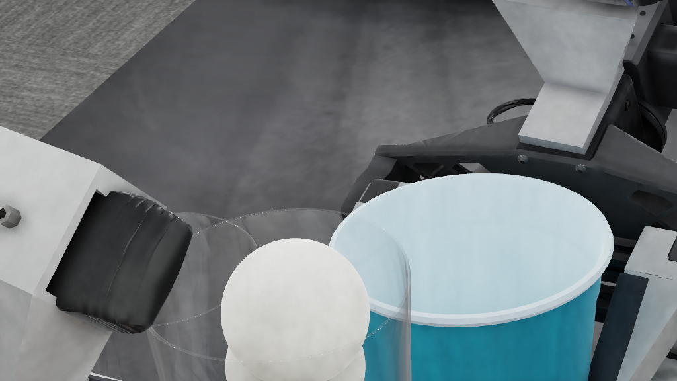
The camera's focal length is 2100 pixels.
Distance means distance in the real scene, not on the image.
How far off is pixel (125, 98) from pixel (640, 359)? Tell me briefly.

About 17.5 inches, straight-line.

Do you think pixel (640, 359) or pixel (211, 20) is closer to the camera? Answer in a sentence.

The closer one is pixel (640, 359).

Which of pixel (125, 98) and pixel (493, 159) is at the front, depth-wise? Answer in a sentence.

It's pixel (493, 159).

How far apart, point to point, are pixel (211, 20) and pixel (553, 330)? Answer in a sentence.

It's about 20.4 inches.

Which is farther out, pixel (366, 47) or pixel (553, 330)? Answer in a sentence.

That would be pixel (366, 47).

